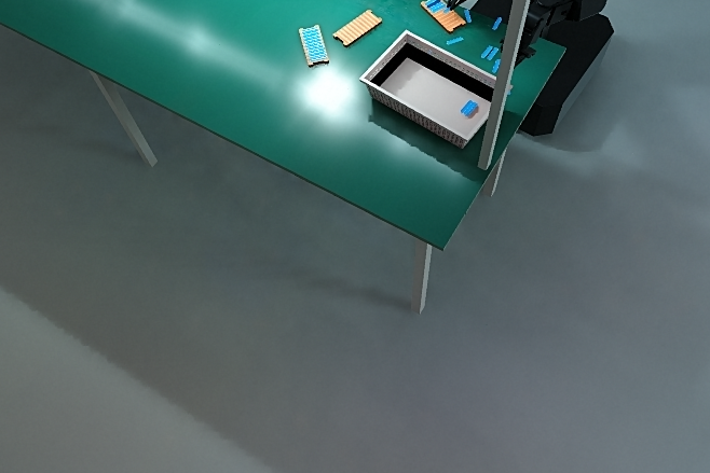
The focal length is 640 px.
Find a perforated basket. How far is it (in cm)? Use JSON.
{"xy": [417, 77], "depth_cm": 220.9}
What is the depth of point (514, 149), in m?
2.91
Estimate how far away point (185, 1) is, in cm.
243.6
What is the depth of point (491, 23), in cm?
230.4
